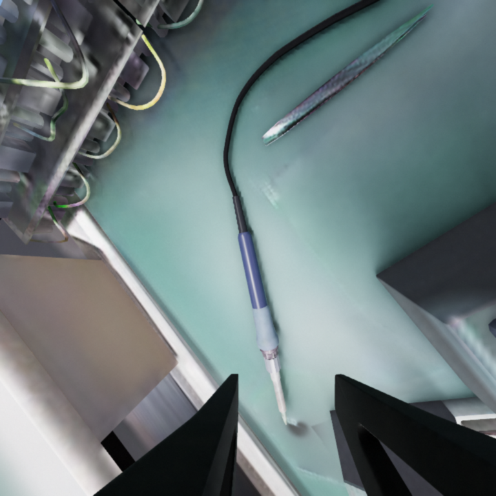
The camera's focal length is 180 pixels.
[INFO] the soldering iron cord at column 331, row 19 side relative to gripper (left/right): right
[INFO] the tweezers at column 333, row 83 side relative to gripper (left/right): right
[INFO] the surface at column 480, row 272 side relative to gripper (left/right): right
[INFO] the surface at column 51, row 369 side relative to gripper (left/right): left
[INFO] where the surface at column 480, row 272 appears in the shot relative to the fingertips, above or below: above
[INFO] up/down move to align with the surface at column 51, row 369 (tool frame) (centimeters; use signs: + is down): 5.0
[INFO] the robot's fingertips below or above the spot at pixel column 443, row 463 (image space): above
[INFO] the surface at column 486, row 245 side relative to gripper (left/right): right
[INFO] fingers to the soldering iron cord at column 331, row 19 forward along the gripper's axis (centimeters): 7.3
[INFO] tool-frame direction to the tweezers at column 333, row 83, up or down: up
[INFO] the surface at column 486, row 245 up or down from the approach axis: up
